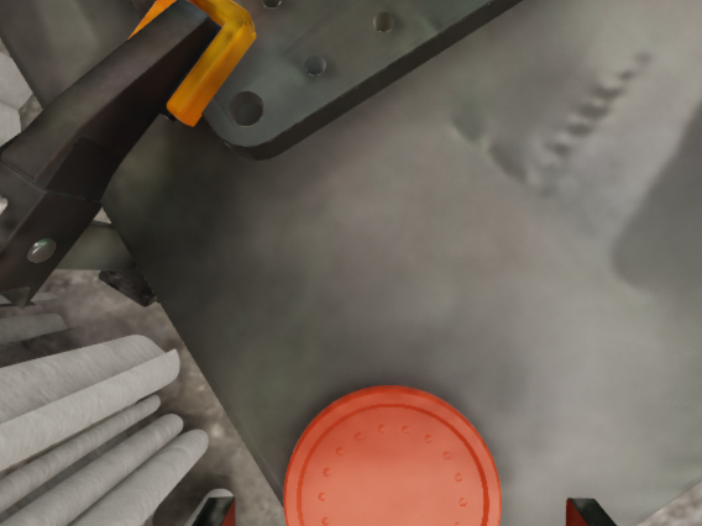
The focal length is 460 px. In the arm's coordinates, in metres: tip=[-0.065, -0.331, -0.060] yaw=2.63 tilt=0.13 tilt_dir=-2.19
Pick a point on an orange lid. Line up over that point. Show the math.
Orange lid: at (367, 475)
Spot straight below the gripper: (390, 486)
Offset right in the picture ≈ -0.006 m
Offset up in the picture ≈ 0.003 m
Picture right, in the arm's axes = (cos(yaw), sin(yaw)) = (cos(2.63), sin(2.63)) = (-0.872, 0.490)
Picture up, in the arm's axes = (-sin(yaw), cos(yaw)) = (-0.490, -0.872)
Move = offset right × picture right + offset up × picture up = -0.006 × (-0.872, 0.490) + 0.003 × (-0.490, -0.872) = (0.004, -0.006) m
New position = tip + move = (-0.065, -0.331) + (0.004, -0.006) = (-0.061, -0.337) m
Distance to move = √(0.004² + (-0.006)²) = 0.007 m
Lined up to begin with (within 0.02 m)? 0.007 < 0.02, so yes
